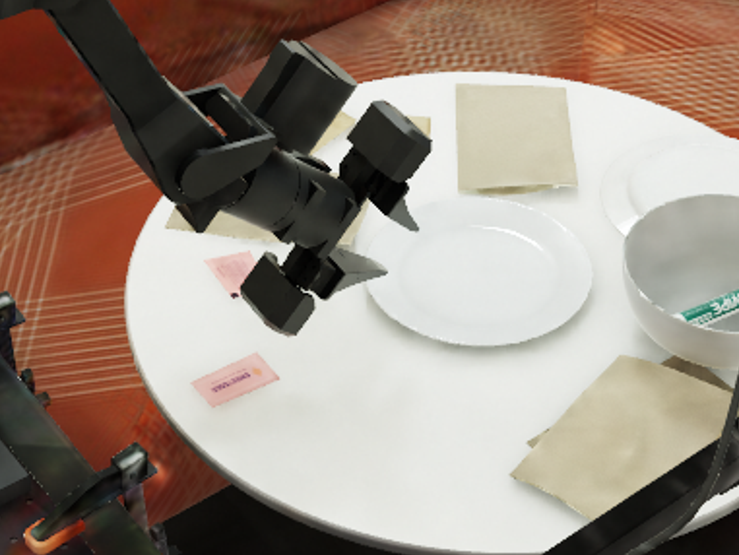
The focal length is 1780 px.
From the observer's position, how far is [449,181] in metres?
1.595

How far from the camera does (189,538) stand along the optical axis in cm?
220.5

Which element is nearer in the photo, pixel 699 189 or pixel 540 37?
pixel 699 189

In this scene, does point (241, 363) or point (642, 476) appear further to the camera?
point (241, 363)

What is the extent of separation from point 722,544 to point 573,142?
76.6 cm

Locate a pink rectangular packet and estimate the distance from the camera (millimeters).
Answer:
(210,385), 1393 millimeters

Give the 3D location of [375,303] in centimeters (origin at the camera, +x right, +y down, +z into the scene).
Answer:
(0.5, 2.2, 147.1)

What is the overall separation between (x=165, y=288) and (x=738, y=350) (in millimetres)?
470

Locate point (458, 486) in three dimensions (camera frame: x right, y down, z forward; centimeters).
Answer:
(6.6, 15.5, 131.8)

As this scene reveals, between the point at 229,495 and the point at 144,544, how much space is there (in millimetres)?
1039

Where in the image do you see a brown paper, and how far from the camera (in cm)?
(513, 132), 164.6 cm

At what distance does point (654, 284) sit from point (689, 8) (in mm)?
897

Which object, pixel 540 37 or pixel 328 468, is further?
pixel 540 37

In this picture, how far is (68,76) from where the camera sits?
205.7 cm

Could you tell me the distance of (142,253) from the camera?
1519 mm

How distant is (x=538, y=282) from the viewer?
1.487 metres

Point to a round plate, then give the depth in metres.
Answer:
(468,268), 1.500 metres

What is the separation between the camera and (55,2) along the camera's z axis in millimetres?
1073

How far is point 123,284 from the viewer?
1.907m

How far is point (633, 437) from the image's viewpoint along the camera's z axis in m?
1.343
